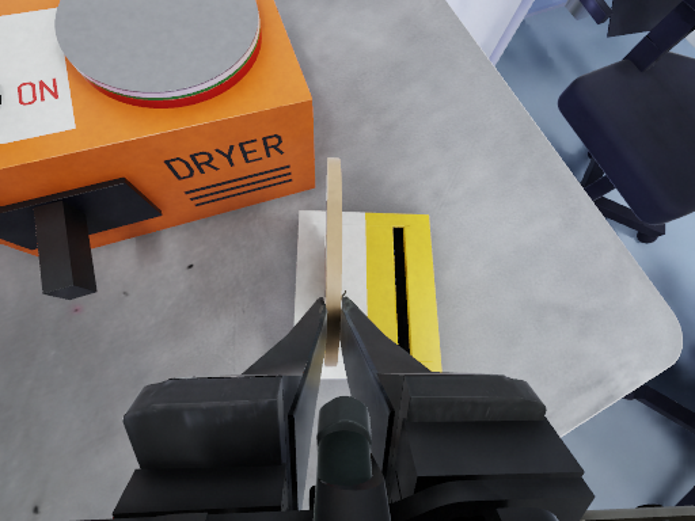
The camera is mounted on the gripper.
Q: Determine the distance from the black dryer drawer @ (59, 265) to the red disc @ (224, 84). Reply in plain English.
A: Somewhere around 140 mm.
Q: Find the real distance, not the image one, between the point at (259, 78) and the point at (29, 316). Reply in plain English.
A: 249 mm or so.
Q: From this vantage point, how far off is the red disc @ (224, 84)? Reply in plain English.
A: Looks like 183 mm.
